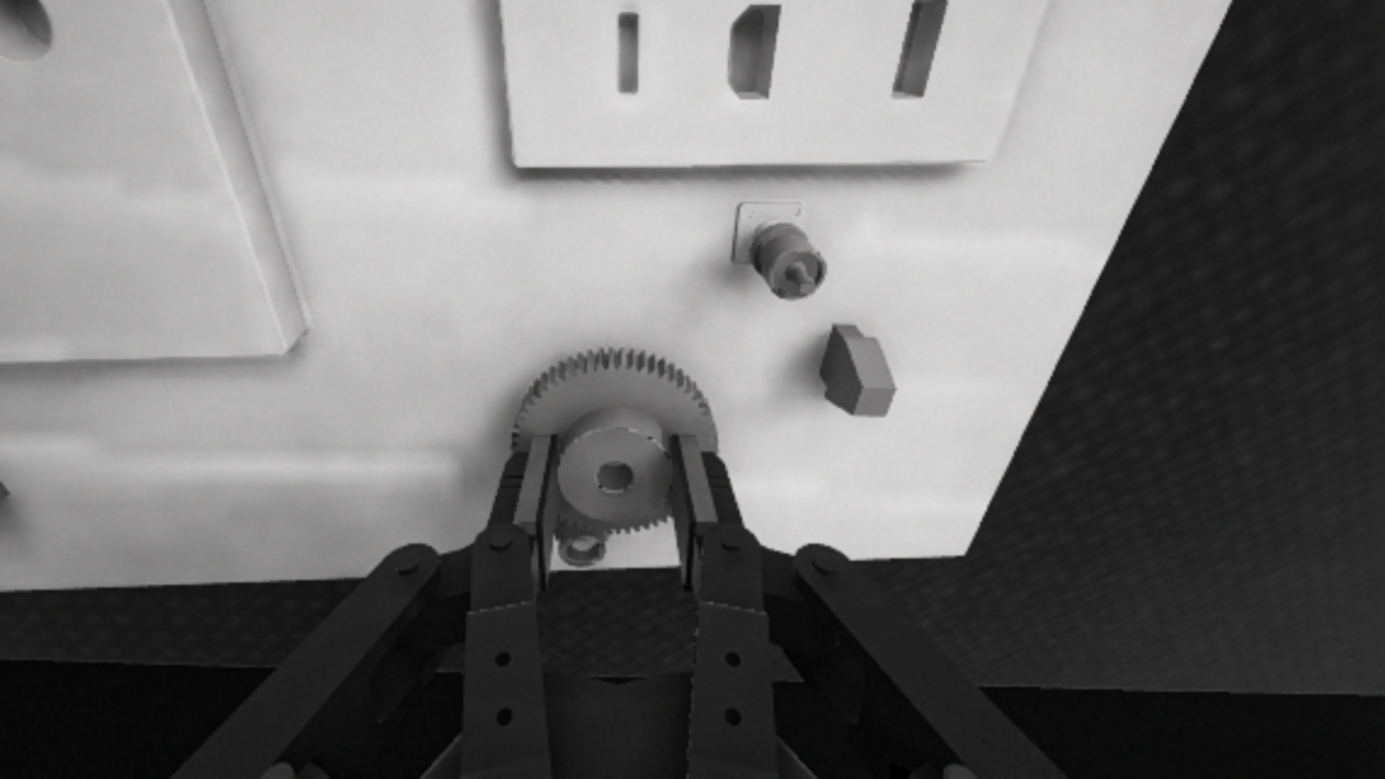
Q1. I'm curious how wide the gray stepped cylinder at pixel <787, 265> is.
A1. approx. 1.3 centimeters

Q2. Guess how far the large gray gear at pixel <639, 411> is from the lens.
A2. approx. 16.0 centimeters

